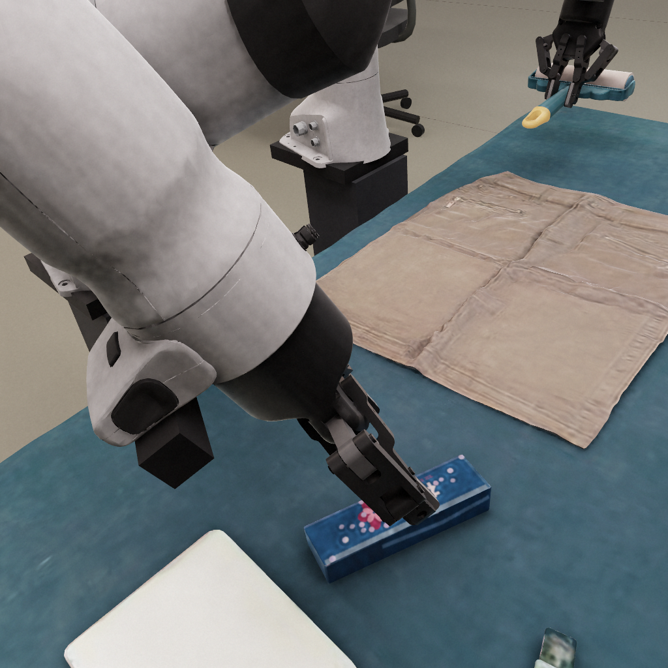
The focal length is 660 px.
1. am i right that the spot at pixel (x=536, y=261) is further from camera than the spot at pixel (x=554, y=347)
Yes
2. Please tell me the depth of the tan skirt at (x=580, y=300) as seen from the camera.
833mm
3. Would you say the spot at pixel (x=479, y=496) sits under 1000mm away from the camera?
Yes
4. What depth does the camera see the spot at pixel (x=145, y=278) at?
265mm
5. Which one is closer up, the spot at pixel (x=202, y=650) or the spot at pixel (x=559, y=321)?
The spot at pixel (x=202, y=650)
